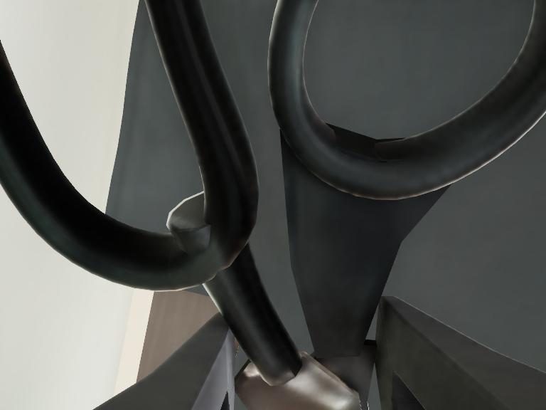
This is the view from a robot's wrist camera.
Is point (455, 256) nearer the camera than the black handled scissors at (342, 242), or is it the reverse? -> The black handled scissors at (342, 242), I think.
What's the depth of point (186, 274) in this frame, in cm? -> 8.0 cm or so.
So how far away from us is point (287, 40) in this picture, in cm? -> Point (287, 40) sits about 6.6 cm away.
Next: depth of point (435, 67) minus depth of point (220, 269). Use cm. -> Point (435, 67) sits 6.2 cm further back.
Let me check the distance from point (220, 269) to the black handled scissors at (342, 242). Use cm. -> That's roughly 1.9 cm.
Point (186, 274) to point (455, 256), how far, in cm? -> Roughly 11.4 cm.
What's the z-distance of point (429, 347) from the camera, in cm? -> Somewhere near 7.0 cm.
